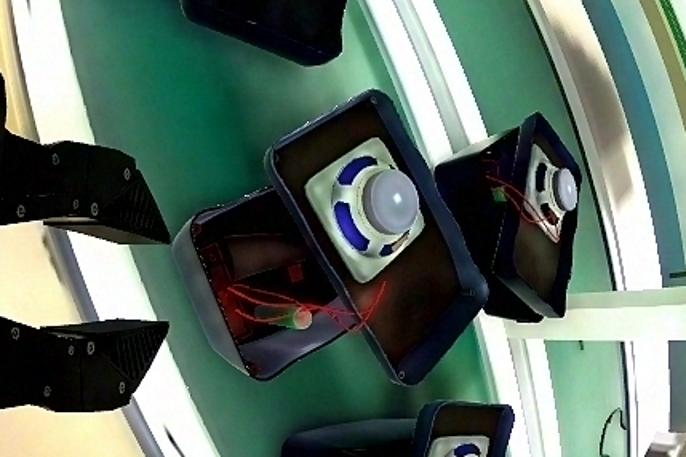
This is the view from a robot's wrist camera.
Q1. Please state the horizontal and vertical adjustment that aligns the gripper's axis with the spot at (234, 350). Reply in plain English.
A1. It needs 1.3 cm to the right and 5.0 cm down.

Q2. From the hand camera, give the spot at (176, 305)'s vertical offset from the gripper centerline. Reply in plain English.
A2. It's 1.9 cm down.

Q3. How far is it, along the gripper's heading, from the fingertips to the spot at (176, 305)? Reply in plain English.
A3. 18.8 cm more.

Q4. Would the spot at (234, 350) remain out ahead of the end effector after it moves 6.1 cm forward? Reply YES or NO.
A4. YES

